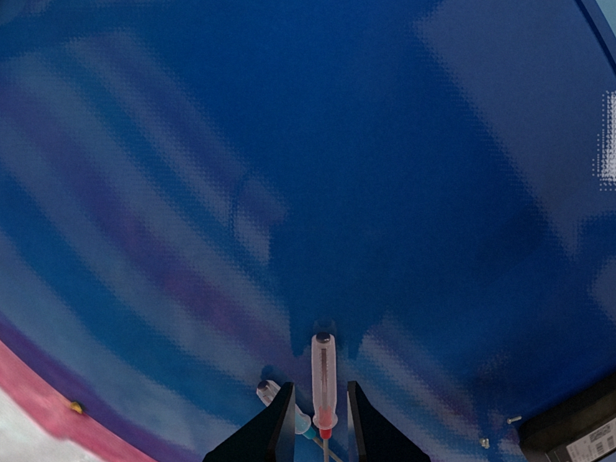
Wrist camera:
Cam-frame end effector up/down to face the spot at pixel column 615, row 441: down
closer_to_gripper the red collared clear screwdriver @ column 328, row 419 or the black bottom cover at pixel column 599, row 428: red collared clear screwdriver
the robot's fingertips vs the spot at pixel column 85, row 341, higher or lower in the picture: lower
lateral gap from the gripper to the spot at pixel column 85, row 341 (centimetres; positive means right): -14
